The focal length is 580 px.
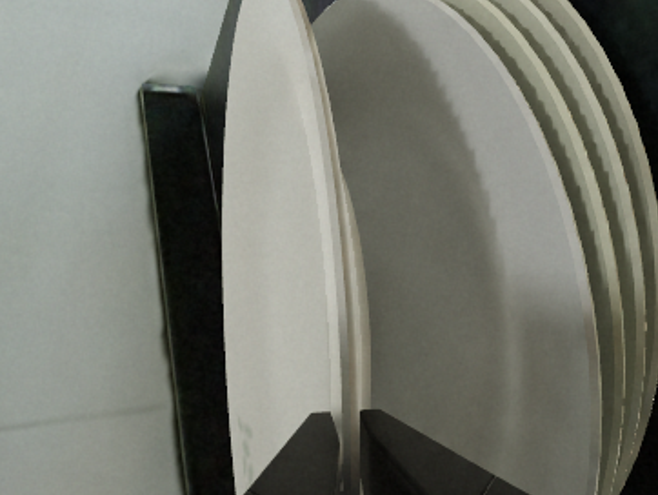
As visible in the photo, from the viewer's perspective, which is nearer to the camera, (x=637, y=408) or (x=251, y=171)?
(x=637, y=408)

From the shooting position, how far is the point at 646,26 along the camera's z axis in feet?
0.448

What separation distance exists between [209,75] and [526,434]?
470 millimetres

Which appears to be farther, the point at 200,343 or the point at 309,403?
the point at 200,343

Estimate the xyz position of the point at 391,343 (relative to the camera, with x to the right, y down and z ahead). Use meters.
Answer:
(0.020, 0.030, 0.187)

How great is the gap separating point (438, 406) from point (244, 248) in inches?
4.55

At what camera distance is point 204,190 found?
54.0cm

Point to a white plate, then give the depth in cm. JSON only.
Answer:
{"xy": [284, 317], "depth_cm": 19.7}

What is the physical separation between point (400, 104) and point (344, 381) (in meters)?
0.102

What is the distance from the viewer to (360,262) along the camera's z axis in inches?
5.17

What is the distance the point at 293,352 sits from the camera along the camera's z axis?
183 mm

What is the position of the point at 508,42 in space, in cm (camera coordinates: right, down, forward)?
(3.8, -4.3, 12.5)

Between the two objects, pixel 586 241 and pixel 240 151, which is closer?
pixel 586 241

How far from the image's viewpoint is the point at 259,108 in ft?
0.650

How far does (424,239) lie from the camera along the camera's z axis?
6.52 inches

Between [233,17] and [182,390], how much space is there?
0.292m

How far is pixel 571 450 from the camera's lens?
10.5 centimetres

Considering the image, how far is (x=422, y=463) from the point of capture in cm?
7.7
